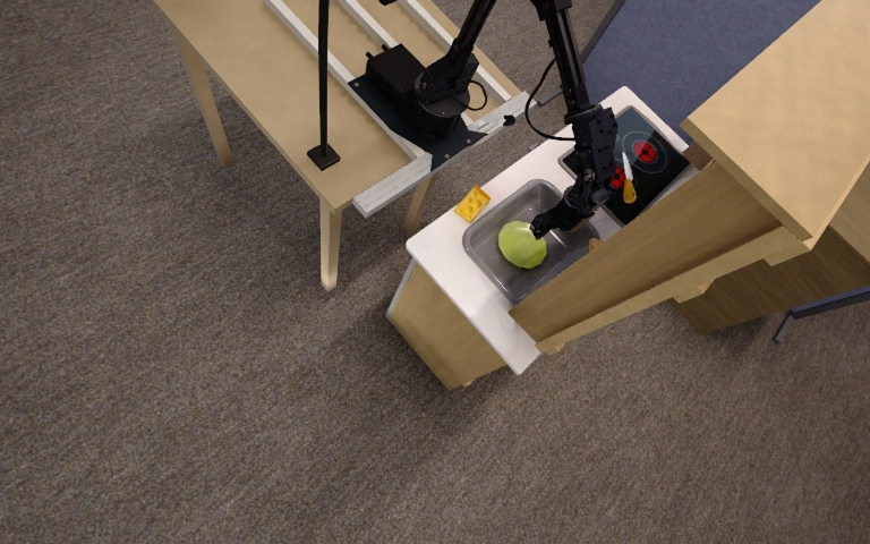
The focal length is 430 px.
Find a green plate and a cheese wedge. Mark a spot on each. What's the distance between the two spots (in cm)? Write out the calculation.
Green plate: at (525, 251), depth ≈ 82.7 cm
Cheese wedge: at (470, 209), depth ≈ 75.1 cm
Offset in the image plane ≈ 13.1 cm
Depth offset = 82.7 - 75.1 = 7.6 cm
Total distance = sqrt(offset in the image plane^2 + depth offset^2) = sqrt(13.1^2 + 7.6^2) = 15.1 cm
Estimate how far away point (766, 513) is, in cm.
128.9
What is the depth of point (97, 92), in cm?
128.3
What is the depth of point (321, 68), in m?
0.59
